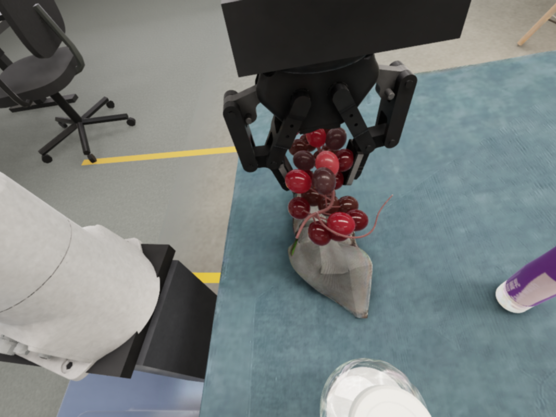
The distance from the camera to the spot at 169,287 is 16.2 inches.
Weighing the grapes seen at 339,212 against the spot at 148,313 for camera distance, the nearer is the grapes seen at 339,212.
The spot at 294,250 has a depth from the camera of 13.8 inches.
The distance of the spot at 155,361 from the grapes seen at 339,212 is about 13.0 inches.
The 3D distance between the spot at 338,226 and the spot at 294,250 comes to 5.7 inches.
